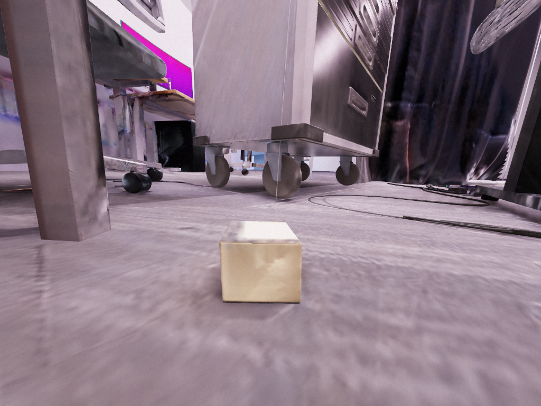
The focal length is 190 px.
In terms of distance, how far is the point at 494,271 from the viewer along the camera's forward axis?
19.3 cm

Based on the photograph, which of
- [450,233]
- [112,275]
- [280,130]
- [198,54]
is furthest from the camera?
[198,54]

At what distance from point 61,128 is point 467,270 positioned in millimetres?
445

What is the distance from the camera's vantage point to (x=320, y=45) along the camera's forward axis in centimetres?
43.9

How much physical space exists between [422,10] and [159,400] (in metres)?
2.089

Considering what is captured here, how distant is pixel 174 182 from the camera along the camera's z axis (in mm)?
920

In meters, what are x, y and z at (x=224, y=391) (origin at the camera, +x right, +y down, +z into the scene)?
(-0.020, 0.081, 0.083)

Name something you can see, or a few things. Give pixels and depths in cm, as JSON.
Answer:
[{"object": "beige block", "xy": [247, 272], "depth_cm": 13.2}]

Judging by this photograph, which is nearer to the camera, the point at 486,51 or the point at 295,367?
the point at 295,367

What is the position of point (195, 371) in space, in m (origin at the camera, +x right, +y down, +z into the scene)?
(-0.035, 0.078, 0.090)

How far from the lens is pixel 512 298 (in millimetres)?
153

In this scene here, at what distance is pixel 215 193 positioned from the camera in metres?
0.638

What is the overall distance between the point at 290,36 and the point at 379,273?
49.4 centimetres

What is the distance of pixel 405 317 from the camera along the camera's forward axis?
0.420ft

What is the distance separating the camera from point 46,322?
0.114 meters

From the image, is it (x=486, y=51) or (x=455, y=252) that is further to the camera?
(x=486, y=51)

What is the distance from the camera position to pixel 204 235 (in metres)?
0.261

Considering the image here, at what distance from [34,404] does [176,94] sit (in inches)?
78.08
